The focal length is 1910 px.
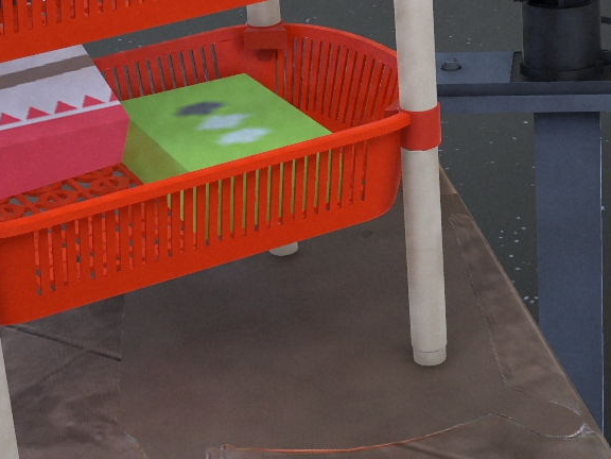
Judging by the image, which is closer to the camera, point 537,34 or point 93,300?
point 93,300

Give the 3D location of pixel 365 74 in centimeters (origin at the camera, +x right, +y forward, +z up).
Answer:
(3.6, 116.3, 9.4)

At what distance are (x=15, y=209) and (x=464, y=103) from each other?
0.478 m

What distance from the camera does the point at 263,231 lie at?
1046 mm

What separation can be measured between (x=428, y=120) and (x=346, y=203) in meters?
0.065

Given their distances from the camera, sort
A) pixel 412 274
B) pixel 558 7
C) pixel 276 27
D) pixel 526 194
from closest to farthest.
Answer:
pixel 412 274
pixel 276 27
pixel 558 7
pixel 526 194

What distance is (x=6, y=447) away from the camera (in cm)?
99.5

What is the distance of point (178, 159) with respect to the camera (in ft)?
3.525

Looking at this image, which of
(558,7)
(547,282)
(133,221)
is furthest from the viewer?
(547,282)

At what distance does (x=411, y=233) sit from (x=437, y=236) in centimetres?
1.5

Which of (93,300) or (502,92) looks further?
(502,92)

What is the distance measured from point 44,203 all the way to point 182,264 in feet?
0.443

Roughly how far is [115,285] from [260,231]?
87 millimetres

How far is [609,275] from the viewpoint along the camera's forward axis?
2.651m

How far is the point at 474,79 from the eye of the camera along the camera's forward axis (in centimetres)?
149.5

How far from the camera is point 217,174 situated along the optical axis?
100.0 cm

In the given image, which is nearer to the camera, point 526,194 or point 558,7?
point 558,7

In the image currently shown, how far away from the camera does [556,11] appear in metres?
1.458

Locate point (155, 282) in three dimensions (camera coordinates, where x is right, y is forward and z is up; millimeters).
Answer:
(-80, 1027, -28)

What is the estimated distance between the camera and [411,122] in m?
1.054

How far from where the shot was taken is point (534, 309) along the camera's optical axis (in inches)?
101.39

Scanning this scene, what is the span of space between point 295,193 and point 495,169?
6.562 feet

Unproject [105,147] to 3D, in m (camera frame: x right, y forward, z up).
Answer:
(-0.113, 1.086, 0.047)
